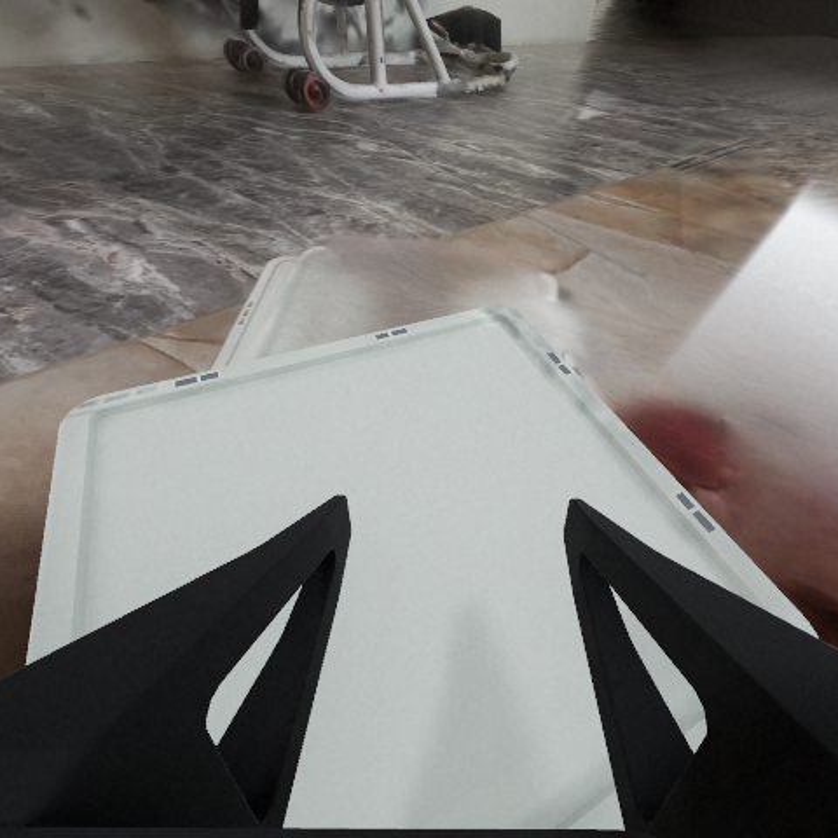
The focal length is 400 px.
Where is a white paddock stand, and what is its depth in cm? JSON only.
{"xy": [496, 72], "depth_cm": 118.6}
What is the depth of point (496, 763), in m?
0.135
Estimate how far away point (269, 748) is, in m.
0.077
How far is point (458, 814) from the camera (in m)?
0.127
